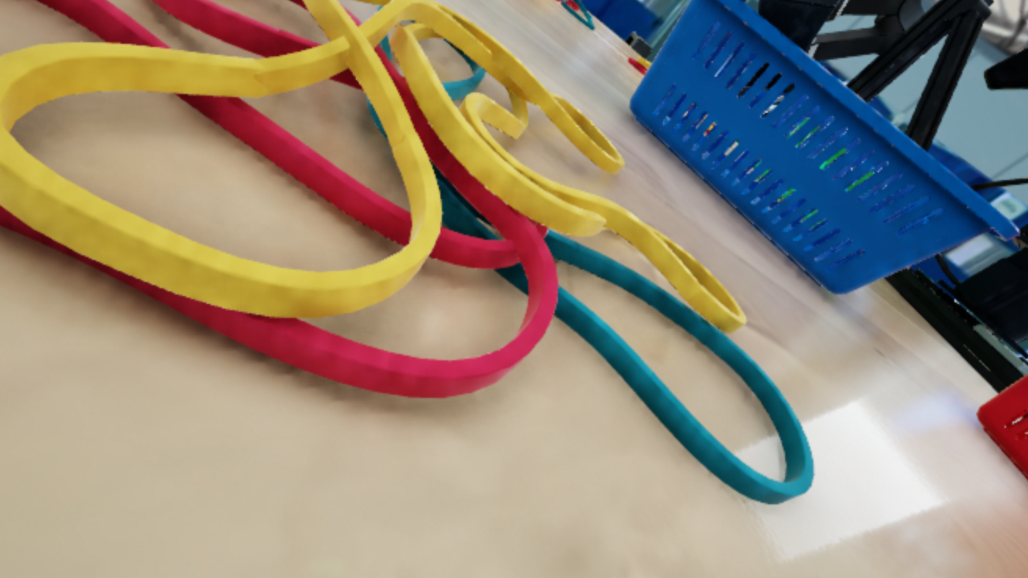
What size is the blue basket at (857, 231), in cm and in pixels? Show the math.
Physical size ≈ 13.4 cm
Edge pixels: (662, 46), (922, 259)
Apparent size = √((922 − 662)² + (259 − 46)²) = 336 px
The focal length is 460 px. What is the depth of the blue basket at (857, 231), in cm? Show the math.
Distance = focal length × physical size / apparent size = 460 × 13.4 / 336 = 18.3 cm
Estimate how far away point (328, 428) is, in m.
0.035
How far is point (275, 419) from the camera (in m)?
0.033
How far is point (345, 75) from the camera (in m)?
0.061
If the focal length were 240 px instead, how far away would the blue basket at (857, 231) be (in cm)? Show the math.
Distance = focal length × physical size / apparent size = 240 × 13.4 / 336 = 9.6 cm
